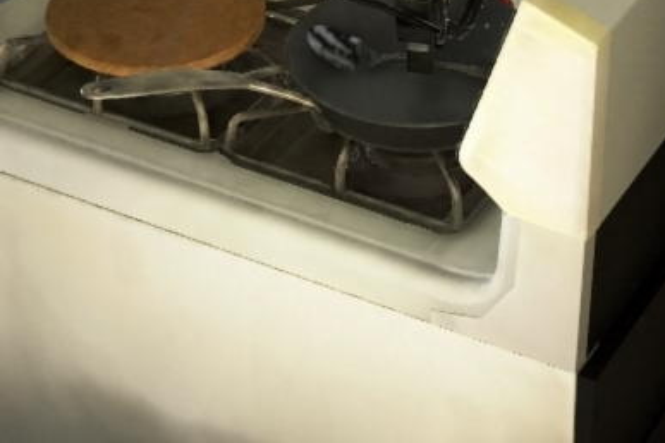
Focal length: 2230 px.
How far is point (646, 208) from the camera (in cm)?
164.2
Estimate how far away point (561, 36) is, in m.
1.44
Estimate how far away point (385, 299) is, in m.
1.65
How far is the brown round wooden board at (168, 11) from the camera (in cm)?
182.8
